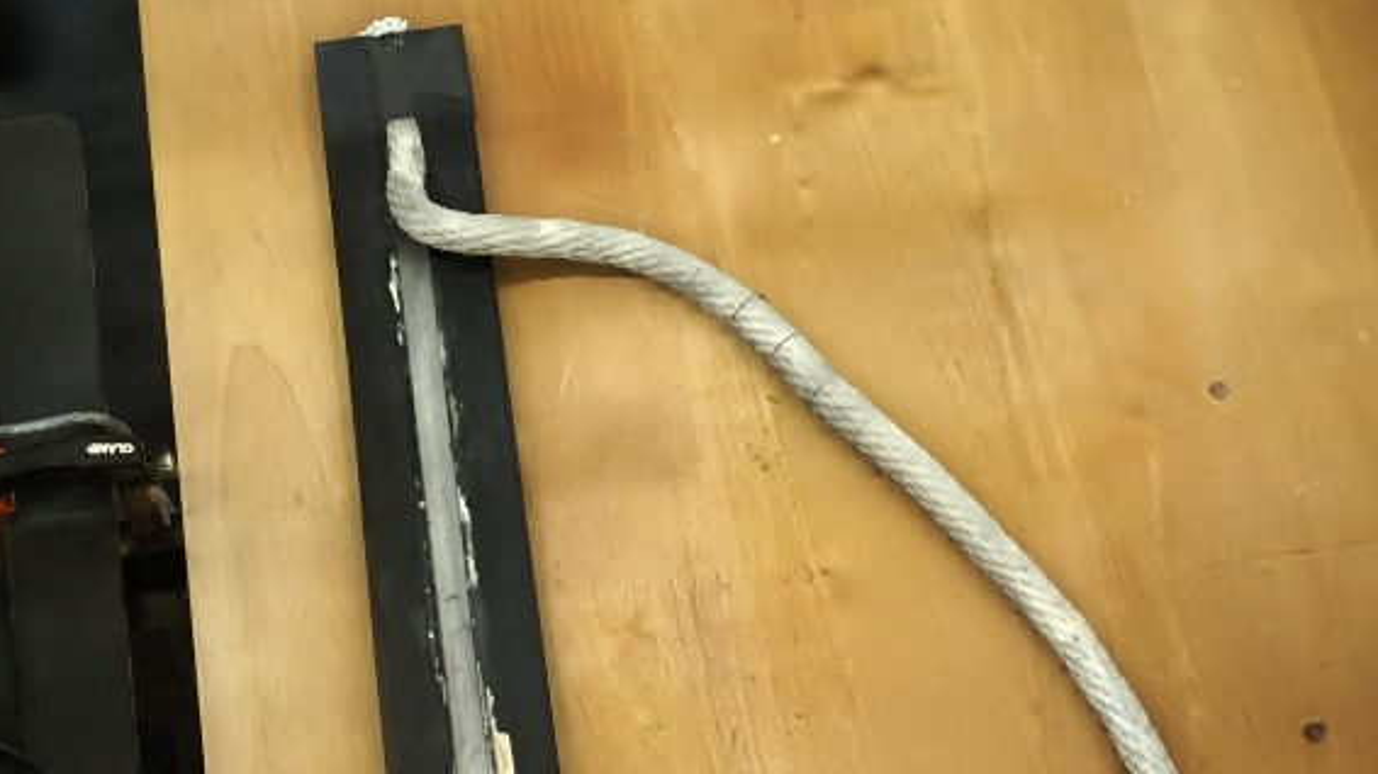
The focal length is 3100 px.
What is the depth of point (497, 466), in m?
1.301
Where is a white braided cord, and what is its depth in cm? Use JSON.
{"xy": [897, 463], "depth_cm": 130.1}
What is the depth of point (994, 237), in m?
1.375
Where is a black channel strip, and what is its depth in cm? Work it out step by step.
Location: (485, 675)
Endpoints: (353, 407), (508, 392)
Size in the image = √((508 - 353)² + (407 - 392)²) = 156 px
Real size ≈ 6.6 cm
Depth = focal length · real size / size in the image = 3100 · 6.6 / 156 = 131.2 cm
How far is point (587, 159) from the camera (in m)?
1.402
